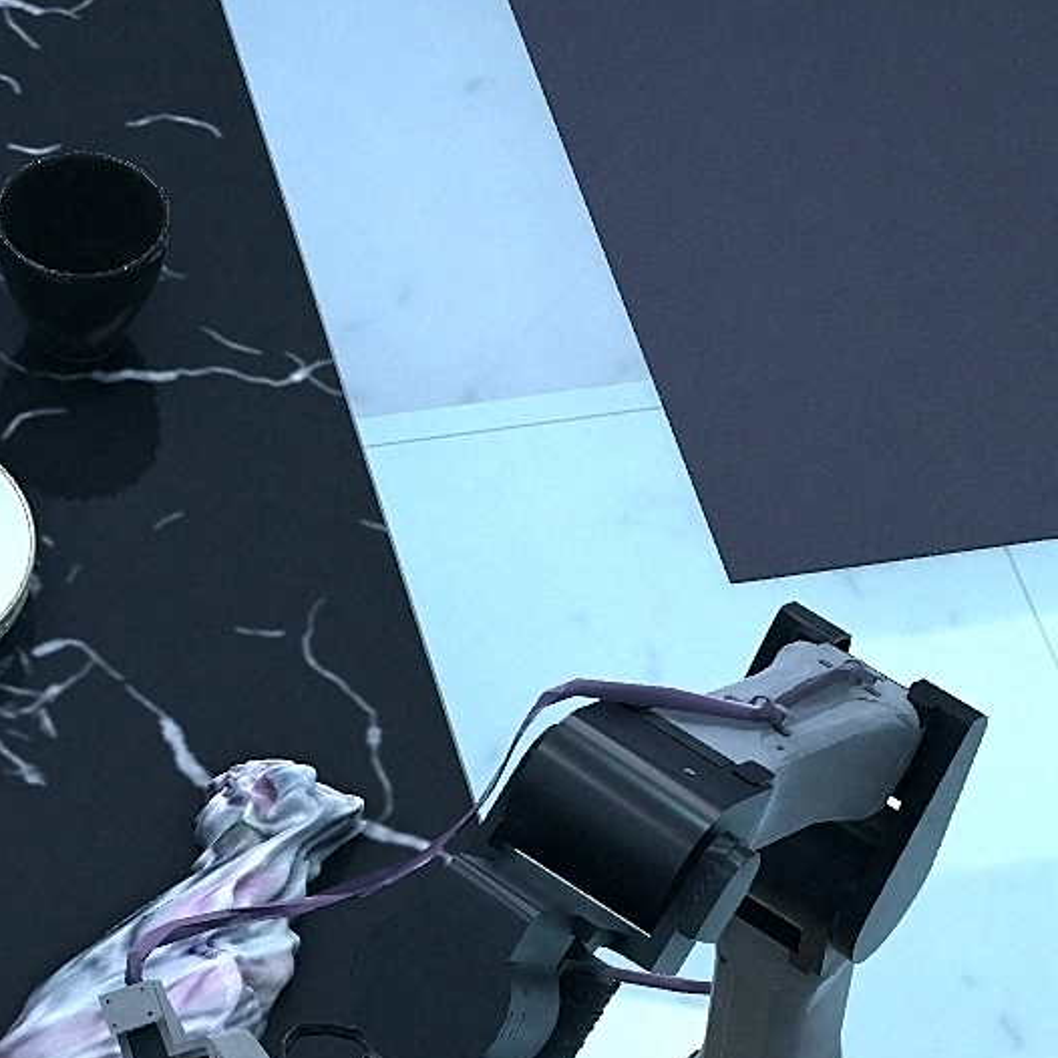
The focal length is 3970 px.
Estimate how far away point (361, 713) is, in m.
1.674
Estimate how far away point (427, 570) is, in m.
2.806
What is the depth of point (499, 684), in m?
2.743
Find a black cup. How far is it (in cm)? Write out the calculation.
Pixel: (93, 248)
Edge pixels: (81, 153), (81, 362)
Span in the image = 362 - 153 = 209 px
Actual span ≈ 9.3 cm
Depth = focal length × actual span / span in the image = 3970 × 9.3 / 209 = 176.7 cm
